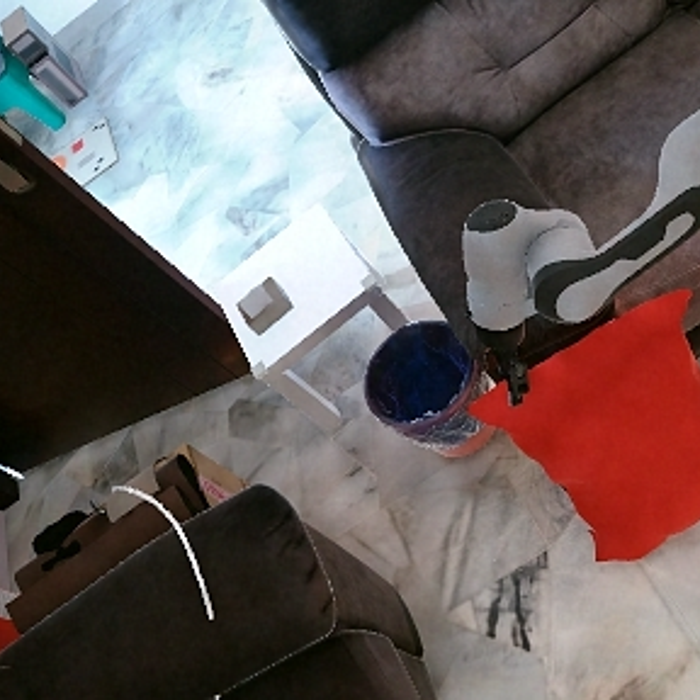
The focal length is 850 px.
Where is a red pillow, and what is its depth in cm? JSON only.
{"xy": [606, 433], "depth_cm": 141.3}
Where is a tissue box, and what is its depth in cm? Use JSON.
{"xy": [258, 322], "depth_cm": 196.1}
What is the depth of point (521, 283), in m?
1.208
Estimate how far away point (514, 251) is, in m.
1.156
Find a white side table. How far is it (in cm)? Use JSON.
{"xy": [295, 258], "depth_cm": 206.8}
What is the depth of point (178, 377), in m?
2.379
